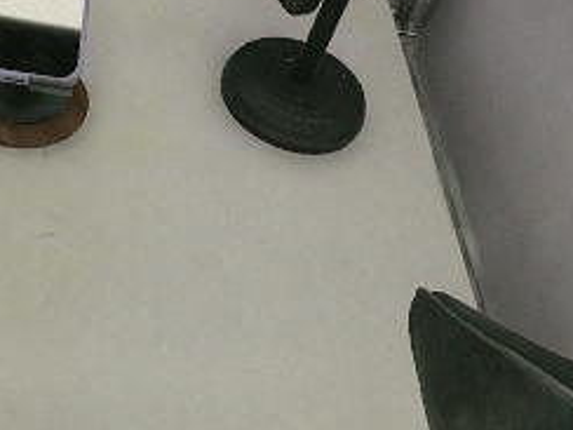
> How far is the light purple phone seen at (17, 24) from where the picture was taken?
415 millimeters
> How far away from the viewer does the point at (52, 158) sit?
460 millimeters
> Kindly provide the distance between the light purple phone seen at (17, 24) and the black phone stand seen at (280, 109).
195 millimeters
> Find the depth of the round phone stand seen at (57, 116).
472 millimeters
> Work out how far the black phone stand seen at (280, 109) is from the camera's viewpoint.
536 millimeters
